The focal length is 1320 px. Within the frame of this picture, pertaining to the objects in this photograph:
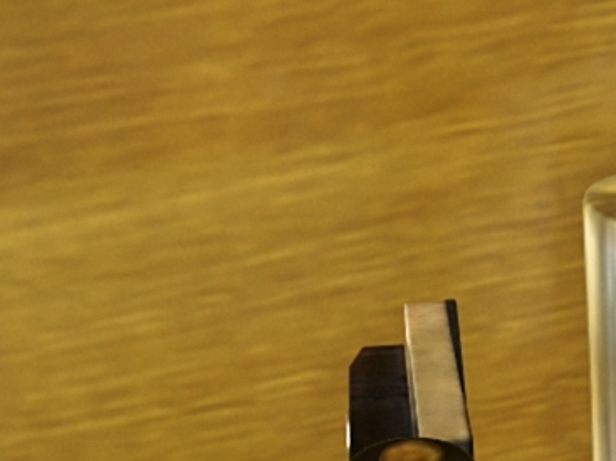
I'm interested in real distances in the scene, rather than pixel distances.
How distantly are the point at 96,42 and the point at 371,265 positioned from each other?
5.5cm

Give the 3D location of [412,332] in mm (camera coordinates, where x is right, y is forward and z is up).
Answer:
(12, 150, -12)

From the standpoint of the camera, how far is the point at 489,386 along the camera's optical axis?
221mm

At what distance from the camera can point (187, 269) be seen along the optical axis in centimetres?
20.8

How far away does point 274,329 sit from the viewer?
213mm

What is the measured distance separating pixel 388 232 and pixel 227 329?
3.0cm

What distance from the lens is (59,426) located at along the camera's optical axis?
21.6cm

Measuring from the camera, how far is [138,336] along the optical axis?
0.211 m

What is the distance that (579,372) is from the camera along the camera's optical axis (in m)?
0.222

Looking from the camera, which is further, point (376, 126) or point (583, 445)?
point (583, 445)

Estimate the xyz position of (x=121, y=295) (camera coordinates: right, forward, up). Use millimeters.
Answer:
(-28, 208, -10)

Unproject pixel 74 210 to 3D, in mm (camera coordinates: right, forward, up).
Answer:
(-35, 202, 3)

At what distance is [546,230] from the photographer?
0.211m

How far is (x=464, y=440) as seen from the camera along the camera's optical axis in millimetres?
126

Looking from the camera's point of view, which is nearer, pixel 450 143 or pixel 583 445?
pixel 450 143

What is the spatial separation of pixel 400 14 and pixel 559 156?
0.035 meters

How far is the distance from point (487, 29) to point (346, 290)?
0.047 m

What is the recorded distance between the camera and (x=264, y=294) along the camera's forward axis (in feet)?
0.691

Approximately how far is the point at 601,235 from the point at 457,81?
0.178ft

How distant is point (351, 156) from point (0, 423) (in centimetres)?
6.9
